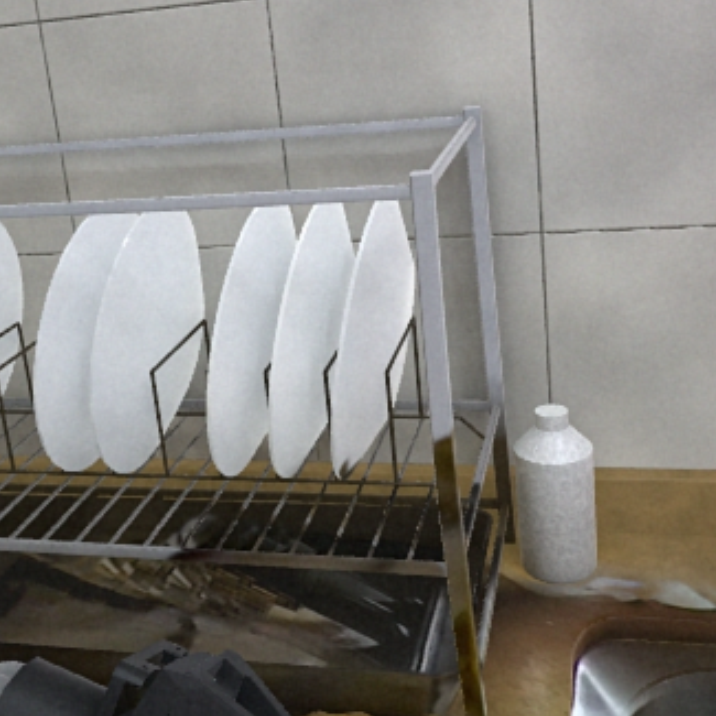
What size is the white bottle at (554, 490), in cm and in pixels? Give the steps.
Physical span ≈ 11.7 cm
Endpoints: (552, 432), (558, 583)
Span in pixels = √((558 - 552)² + (583 - 432)²) = 151 px
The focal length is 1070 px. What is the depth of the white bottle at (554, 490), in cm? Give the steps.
Depth = focal length × physical span / span in pixels = 1070 × 11.7 / 151 = 82.9 cm
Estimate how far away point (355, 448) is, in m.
0.690
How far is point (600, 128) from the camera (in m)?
0.795
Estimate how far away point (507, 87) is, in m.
0.804
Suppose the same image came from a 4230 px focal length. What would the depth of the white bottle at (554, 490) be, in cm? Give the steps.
Depth = focal length × physical span / span in pixels = 4230 × 11.7 / 151 = 327.8 cm
